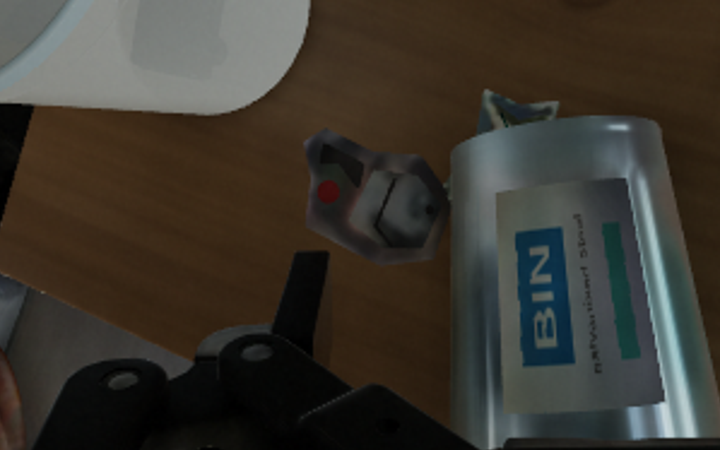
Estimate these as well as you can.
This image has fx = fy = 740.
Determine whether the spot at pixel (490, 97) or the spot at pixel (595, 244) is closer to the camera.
spot at pixel (595, 244)

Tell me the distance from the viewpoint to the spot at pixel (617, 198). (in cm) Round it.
19

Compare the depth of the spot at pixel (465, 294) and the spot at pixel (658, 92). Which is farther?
spot at pixel (658, 92)

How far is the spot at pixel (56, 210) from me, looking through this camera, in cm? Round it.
33

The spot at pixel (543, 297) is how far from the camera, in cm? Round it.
19

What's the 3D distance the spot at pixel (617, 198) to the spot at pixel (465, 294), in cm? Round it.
5

